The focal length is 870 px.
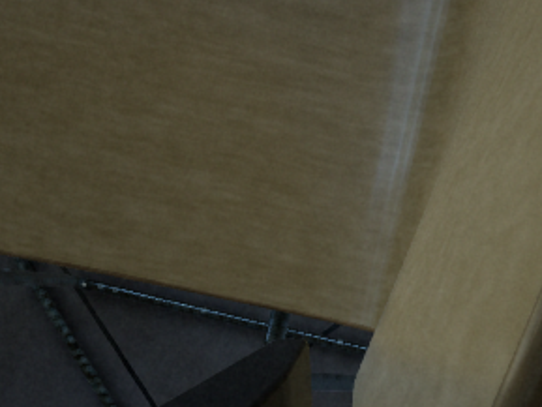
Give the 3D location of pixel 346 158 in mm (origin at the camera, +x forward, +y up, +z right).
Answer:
(494, 25, 43)

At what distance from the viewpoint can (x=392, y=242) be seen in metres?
0.47

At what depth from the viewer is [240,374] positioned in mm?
96

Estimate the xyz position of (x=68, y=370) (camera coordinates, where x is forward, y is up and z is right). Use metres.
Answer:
(1.000, -0.184, -0.216)

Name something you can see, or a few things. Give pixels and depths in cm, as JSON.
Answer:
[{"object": "wooden chair", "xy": [171, 105], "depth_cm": 51.6}]

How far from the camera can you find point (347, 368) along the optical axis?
91.0 centimetres

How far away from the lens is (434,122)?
466mm

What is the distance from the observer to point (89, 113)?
1.718 ft

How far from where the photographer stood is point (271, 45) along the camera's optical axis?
51.0cm

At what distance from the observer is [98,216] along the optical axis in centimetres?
51.8

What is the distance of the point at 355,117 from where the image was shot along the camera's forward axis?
1.625 ft
